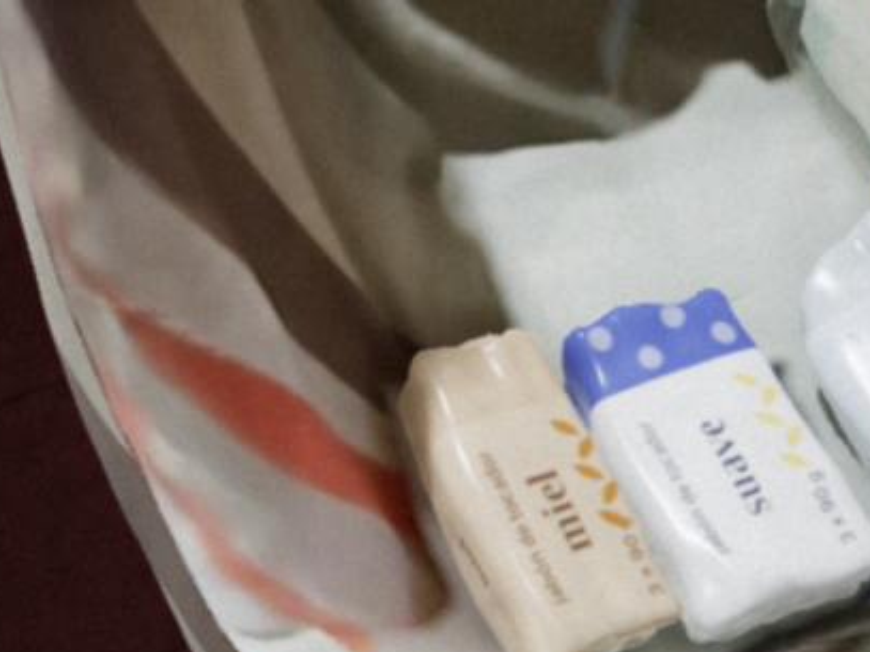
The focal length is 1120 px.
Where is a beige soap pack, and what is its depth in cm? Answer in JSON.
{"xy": [537, 458], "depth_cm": 29.1}
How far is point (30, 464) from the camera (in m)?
1.00
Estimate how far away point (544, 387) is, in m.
0.30
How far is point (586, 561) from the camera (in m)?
0.28
